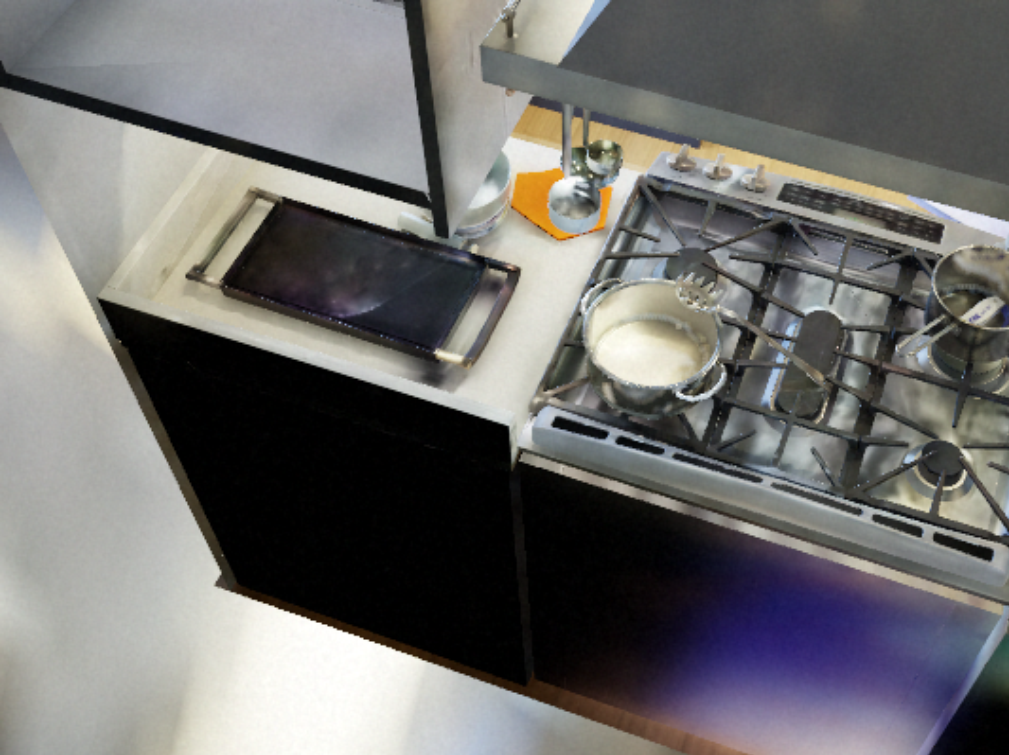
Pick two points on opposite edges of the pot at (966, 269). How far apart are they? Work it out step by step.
Real size ≈ 19.1 cm
Edges: (954, 357), (1006, 250)
Size in the image = √((1006 - 954)² + (357 - 250)²) = 119 px
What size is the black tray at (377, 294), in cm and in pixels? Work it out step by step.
Real size ≈ 51.8 cm
Edges: (215, 236), (499, 321)
Size in the image = √((499 - 215)² + (321 - 236)²) = 296 px
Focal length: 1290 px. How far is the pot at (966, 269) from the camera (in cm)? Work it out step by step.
Depth = focal length × real size / size in the image = 1290 × 19.1 / 119 = 207.1 cm
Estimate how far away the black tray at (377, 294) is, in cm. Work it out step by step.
Depth = focal length × real size / size in the image = 1290 × 51.8 / 296 = 225.8 cm
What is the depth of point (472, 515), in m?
2.173
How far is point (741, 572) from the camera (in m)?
2.051
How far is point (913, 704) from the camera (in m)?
2.204
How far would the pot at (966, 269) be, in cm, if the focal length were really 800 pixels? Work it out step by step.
Depth = focal length × real size / size in the image = 800 × 19.1 / 119 = 128.4 cm
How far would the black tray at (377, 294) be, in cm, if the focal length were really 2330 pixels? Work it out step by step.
Depth = focal length × real size / size in the image = 2330 × 51.8 / 296 = 407.8 cm
